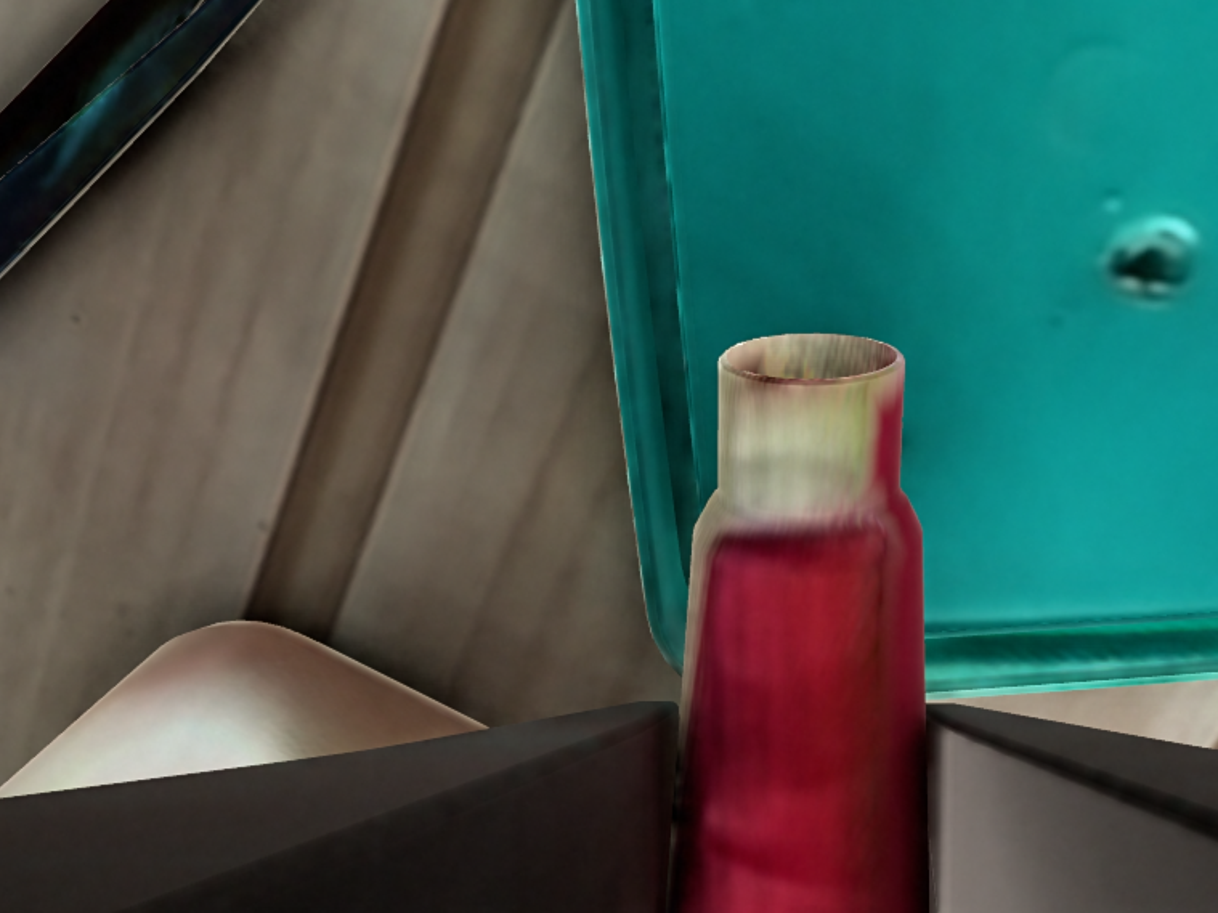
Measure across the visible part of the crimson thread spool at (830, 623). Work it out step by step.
Actual span ≈ 1.1 cm
Edges: (687, 623), (924, 623)
Span in pixels = 924 - 687 = 237 px
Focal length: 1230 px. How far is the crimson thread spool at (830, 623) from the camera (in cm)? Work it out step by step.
Depth = focal length · actual span / span in pixels = 1230 · 1.1 / 237 = 5.7 cm
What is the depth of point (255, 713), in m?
0.127
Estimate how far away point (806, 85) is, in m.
0.112
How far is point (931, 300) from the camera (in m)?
0.120
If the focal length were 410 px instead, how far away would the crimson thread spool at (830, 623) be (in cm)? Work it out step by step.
Depth = focal length · actual span / span in pixels = 410 · 1.1 / 237 = 1.9 cm
